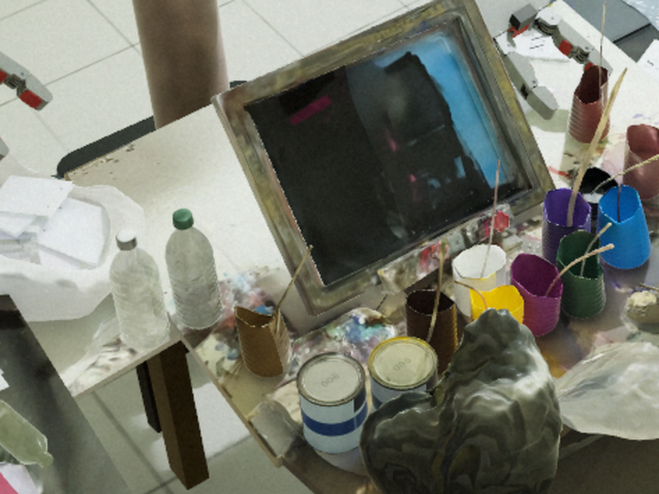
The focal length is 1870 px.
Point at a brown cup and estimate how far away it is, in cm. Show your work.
Pixel: (258, 358)
Edges: (259, 313), (271, 377)
Span in pixels = √((271 - 259)² + (377 - 313)²) = 65 px
Real span ≈ 9.7 cm
Distance = focal length × real span / span in pixels = 1870 × 9.7 / 65 = 279.1 cm
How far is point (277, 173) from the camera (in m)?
2.834
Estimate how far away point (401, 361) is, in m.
2.640
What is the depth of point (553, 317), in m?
2.779
